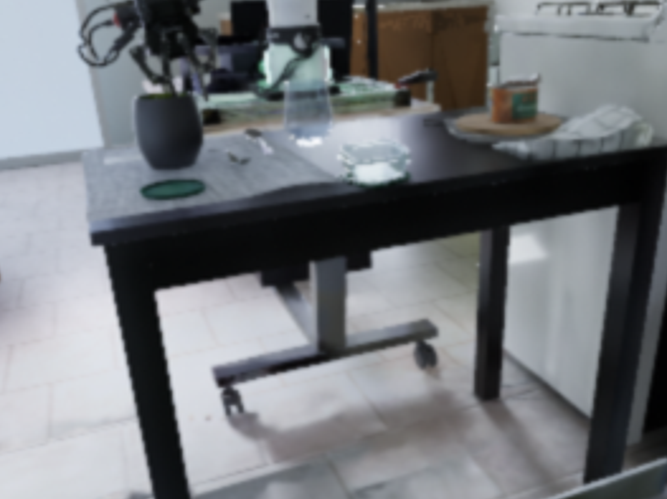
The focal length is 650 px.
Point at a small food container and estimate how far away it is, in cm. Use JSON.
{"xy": [369, 153], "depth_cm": 95.7}
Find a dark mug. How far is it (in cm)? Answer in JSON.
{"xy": [178, 117], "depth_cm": 97.6}
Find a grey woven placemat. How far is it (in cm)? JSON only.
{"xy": [224, 181], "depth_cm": 94.0}
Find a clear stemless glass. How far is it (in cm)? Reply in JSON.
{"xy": [313, 107], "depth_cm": 110.1}
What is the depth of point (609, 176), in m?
1.030
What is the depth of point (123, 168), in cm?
104.6
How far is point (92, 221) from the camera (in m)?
0.797
